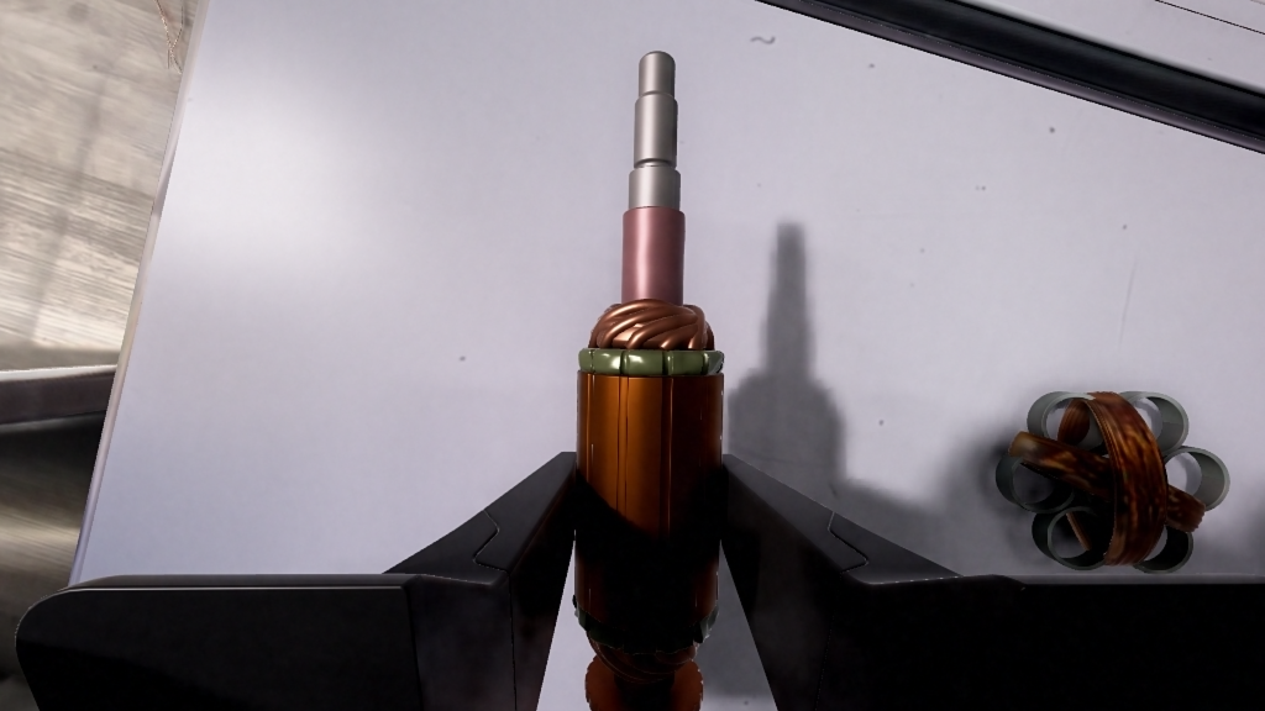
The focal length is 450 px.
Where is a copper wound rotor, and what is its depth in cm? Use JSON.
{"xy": [639, 394], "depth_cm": 8.4}
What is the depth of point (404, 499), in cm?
15.9
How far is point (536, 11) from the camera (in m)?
0.153
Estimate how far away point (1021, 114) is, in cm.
15.9
